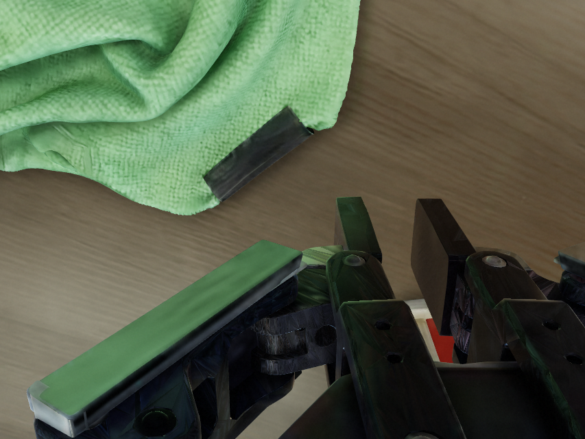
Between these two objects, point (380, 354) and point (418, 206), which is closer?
point (380, 354)

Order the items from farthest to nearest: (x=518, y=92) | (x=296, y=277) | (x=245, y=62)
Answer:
(x=518, y=92)
(x=245, y=62)
(x=296, y=277)

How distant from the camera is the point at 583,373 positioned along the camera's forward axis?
0.287 feet

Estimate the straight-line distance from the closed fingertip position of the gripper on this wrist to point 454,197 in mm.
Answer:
102

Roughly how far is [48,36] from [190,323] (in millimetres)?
144

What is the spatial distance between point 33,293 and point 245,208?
0.113 m

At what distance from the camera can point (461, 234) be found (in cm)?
14.6

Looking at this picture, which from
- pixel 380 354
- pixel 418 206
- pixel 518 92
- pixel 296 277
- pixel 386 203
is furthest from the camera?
pixel 386 203

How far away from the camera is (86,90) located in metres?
0.219

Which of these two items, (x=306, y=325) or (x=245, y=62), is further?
(x=245, y=62)

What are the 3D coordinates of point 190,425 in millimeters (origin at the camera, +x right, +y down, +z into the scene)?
(-14, 28, 82)

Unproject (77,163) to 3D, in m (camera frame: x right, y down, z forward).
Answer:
(-0.086, -0.022, 0.239)

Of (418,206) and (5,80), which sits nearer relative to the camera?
(418,206)

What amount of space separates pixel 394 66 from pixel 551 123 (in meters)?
0.070

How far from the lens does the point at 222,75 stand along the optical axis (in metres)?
0.223

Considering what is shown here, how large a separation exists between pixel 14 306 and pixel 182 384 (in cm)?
23.3

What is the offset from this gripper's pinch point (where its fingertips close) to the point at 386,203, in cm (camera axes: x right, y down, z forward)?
(1.4, -1.1, 9.2)

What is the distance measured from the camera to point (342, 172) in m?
0.259

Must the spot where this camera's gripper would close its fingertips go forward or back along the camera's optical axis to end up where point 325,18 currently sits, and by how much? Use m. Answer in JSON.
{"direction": "forward", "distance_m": 0.054}

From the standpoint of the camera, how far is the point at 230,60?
0.223 meters

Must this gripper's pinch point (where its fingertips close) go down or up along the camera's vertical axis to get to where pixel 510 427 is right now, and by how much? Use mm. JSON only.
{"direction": "down", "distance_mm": 26}

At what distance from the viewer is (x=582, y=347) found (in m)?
0.094

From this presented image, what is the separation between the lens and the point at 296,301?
0.403 feet

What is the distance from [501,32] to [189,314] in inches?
7.31

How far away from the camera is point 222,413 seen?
0.110m

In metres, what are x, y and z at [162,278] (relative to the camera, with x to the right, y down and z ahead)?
(-0.061, 0.028, 0.283)

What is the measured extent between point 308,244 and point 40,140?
122 millimetres
